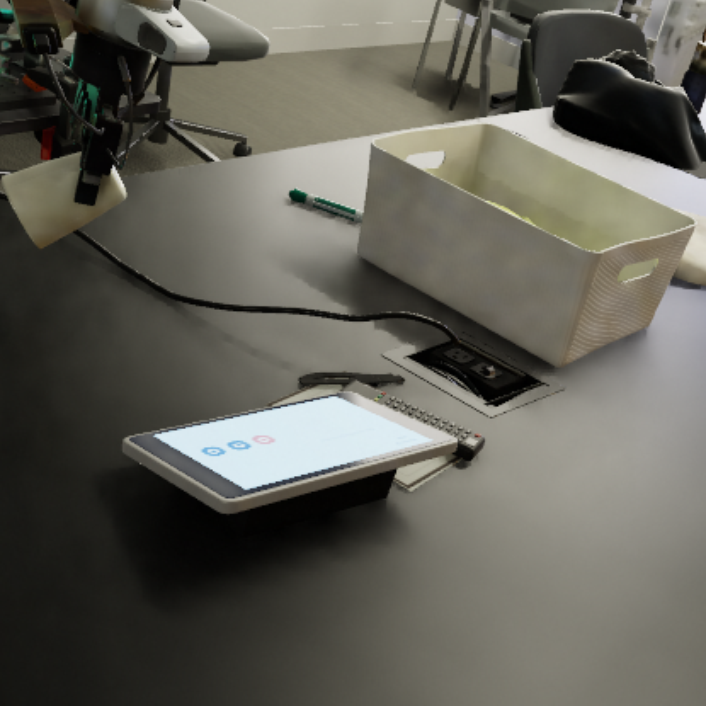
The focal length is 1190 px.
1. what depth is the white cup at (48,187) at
~1.3 meters
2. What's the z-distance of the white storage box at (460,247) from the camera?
~1.6 meters
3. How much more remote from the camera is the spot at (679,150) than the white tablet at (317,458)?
~1.4 meters
